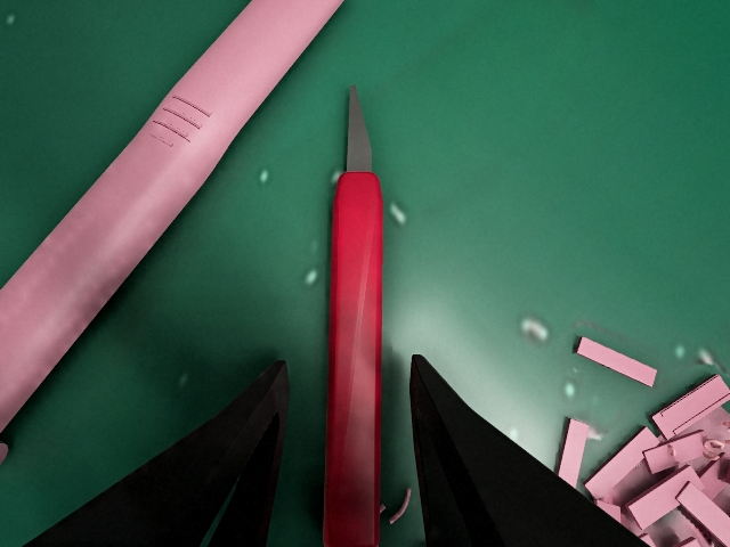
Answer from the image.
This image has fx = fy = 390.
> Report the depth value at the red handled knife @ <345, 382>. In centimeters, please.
Somewhere near 12.0 cm.
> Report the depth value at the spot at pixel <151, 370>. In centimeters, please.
Somewhere near 12.9 cm.
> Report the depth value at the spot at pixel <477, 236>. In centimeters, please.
Somewhere near 14.0 cm.
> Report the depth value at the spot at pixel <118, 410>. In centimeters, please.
Somewhere near 12.7 cm.
